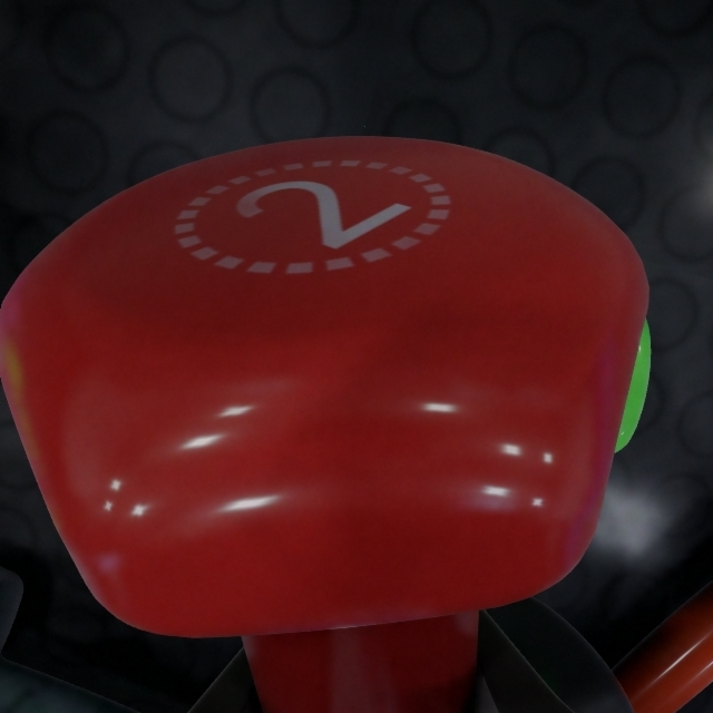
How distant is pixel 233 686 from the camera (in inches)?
3.30

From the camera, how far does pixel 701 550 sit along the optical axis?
0.834 ft

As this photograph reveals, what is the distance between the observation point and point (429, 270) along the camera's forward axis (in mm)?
40

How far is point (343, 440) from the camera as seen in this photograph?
0.033 metres

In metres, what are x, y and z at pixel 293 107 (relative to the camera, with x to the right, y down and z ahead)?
(-0.021, -0.084, 0.215)

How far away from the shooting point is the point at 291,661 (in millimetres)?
64

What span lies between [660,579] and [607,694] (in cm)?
9.0

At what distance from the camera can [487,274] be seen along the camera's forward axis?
3.9 centimetres

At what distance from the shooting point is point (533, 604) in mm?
215

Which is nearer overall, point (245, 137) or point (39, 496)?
point (245, 137)

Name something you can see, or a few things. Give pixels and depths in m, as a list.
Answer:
- red dumbbell (295,339): 0.035 m

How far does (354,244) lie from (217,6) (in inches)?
7.90

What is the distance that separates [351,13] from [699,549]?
238mm

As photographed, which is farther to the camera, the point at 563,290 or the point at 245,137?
the point at 245,137

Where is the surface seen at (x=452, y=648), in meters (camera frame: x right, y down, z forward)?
(0.010, 0.031, 0.068)

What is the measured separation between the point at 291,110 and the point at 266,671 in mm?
187

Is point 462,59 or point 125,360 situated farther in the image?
point 462,59

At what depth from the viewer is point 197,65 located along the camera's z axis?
211 millimetres
